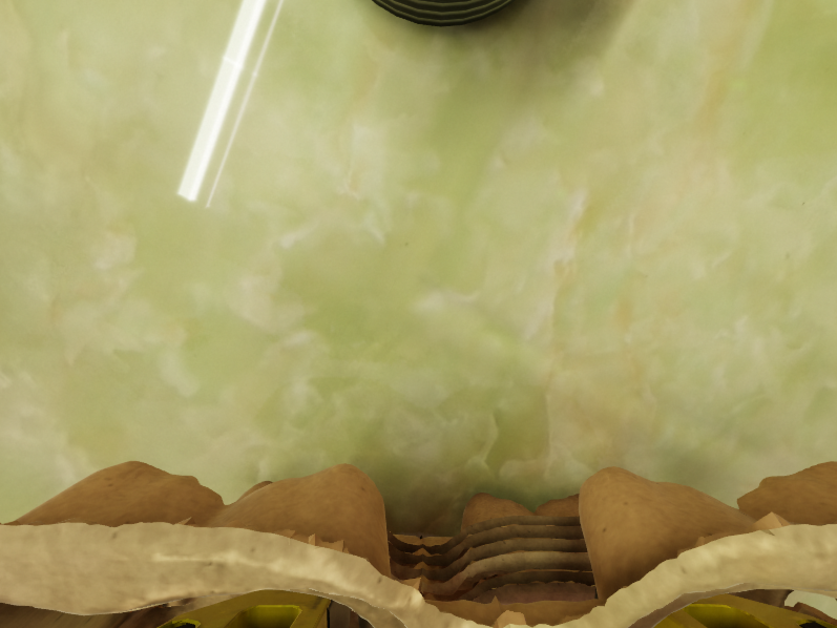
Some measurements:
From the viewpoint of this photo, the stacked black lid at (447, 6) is 14.1 centimetres away.
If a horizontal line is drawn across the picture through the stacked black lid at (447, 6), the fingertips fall below it.
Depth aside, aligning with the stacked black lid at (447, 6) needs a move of 0.2 centimetres left and 15.7 centimetres up.
